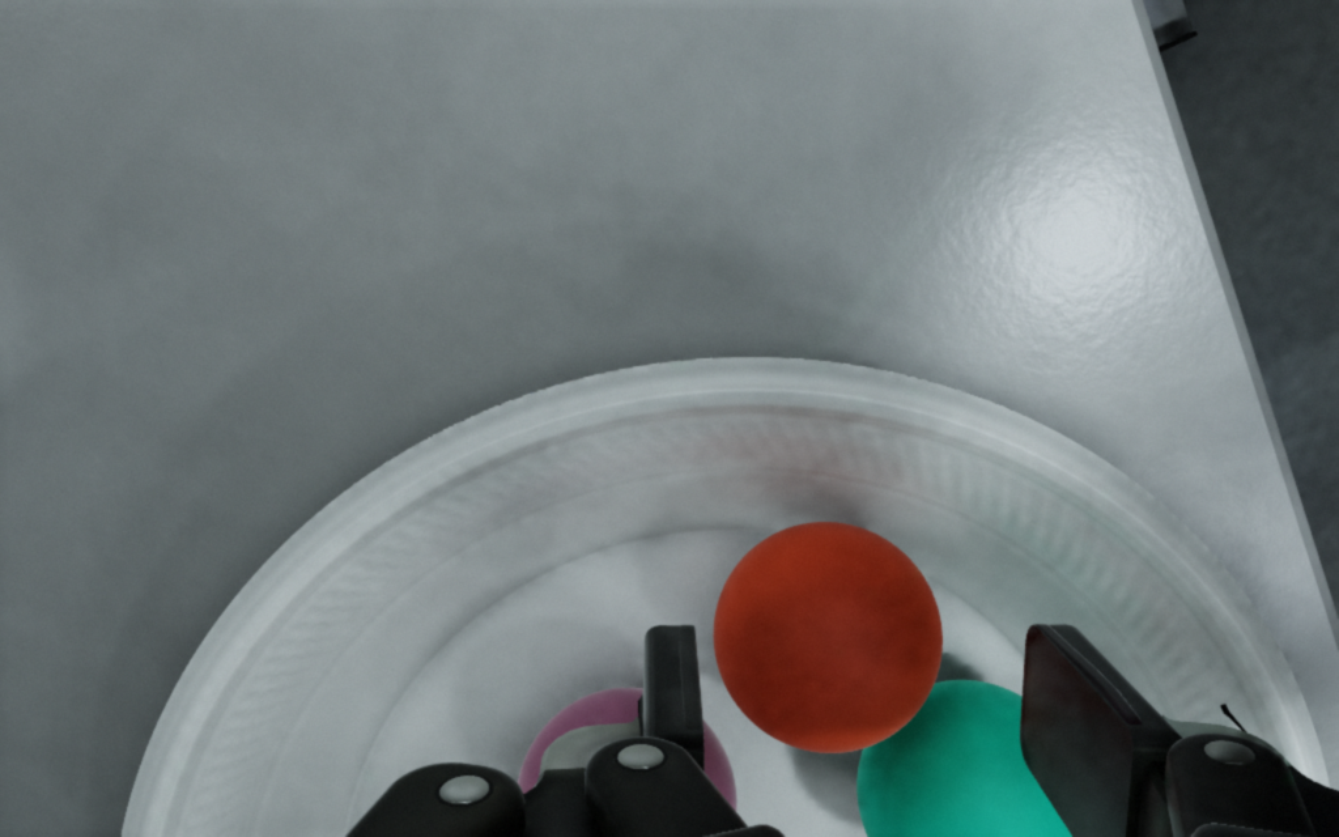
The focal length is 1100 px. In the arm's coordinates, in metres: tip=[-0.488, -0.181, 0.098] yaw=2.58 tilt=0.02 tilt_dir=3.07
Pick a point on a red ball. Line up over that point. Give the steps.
Red ball: at (799, 637)
Where the gripper would land: (846, 660)
Gap right in the picture ≈ -0.007 m
Gap up in the picture ≈ 0.003 m
Picture right, in the arm's axes = (cos(yaw), sin(yaw)) = (cos(2.58), sin(2.58)) = (-0.846, 0.533)
Picture up, in the arm's axes = (-sin(yaw), cos(yaw)) = (-0.533, -0.846)
Move = gap right · picture right + gap up · picture up = -0.007 · (-0.846, 0.533) + 0.003 · (-0.533, -0.846) = (0.004, -0.006) m
Goal = tip + move = (-0.488, -0.181) + (0.004, -0.006) = (-0.484, -0.187) m
Distance to move = √(0.004² + (-0.006)²) = 0.007 m
Lined up to begin with (within 0.02 m)? 0.007 < 0.02, so yes
